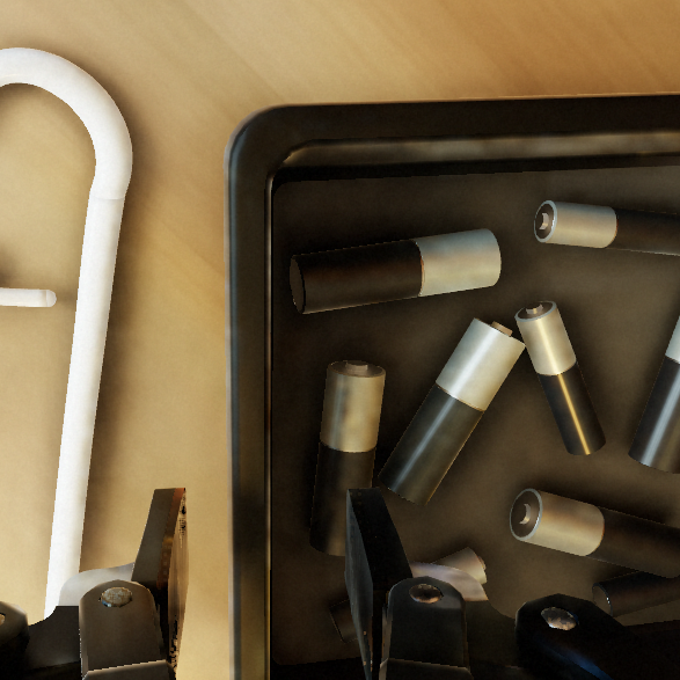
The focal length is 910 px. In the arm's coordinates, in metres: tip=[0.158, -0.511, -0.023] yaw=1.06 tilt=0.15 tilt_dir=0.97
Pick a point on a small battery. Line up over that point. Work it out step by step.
Small battery: at (554, 345)
Spot straight below the gripper: (263, 520)
Gap right in the picture: about 0.081 m
Gap up in the picture: about 0.023 m
Picture right, in the arm's axes = (cos(yaw), sin(yaw)) = (cos(1.06), sin(1.06)) = (0.489, 0.872)
Picture up, in the arm's axes = (-sin(yaw), cos(yaw)) = (-0.872, 0.489)
Move = gap right * picture right + gap up * picture up = 0.081 * (0.489, 0.872) + 0.023 * (-0.872, 0.489) = (0.020, 0.082) m
Goal = tip + move = (0.158, -0.511) + (0.020, 0.082) = (0.178, -0.429) m
Distance to move = sqrt(0.020^2 + 0.082^2) = 0.084 m
Lined up already (within 0.02 m)? 0.084 >= 0.02, so no
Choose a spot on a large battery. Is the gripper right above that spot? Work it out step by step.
Large battery: at (460, 272)
Spot straight below the gripper: (263, 520)
Gap right in the picture: about 0.053 m
Gap up in the picture: about 0.044 m
Picture right, in the arm's axes = (cos(yaw), sin(yaw)) = (cos(1.06), sin(1.06)) = (0.489, 0.872)
Picture up, in the arm's axes = (-sin(yaw), cos(yaw)) = (-0.872, 0.489)
Move = gap right * picture right + gap up * picture up = 0.053 * (0.489, 0.872) + 0.044 * (-0.872, 0.489) = (-0.012, 0.068) m
Goal = tip + move = (0.158, -0.511) + (-0.012, 0.068) = (0.146, -0.443) m
Distance to move = sqrt((-0.012)^2 + 0.068^2) = 0.069 m
Lined up (within 0.02 m)? 0.069 >= 0.02, so no
